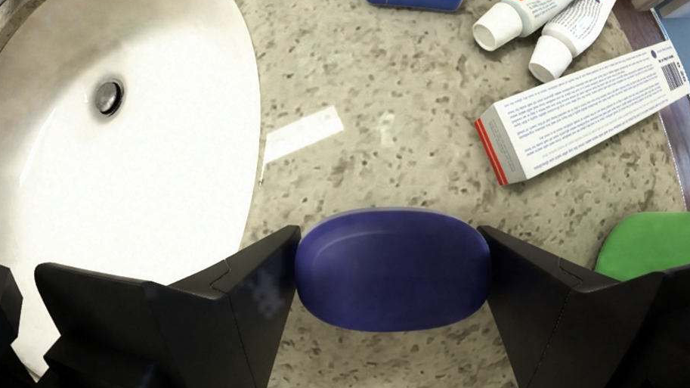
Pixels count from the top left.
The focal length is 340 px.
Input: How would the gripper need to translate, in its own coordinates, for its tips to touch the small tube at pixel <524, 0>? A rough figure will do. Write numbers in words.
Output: right seven centimetres, up ten centimetres, forward seven centimetres
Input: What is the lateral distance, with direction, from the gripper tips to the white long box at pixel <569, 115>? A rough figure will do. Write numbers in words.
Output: right eight centimetres
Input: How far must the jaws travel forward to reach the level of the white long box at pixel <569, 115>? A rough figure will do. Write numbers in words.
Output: three centimetres
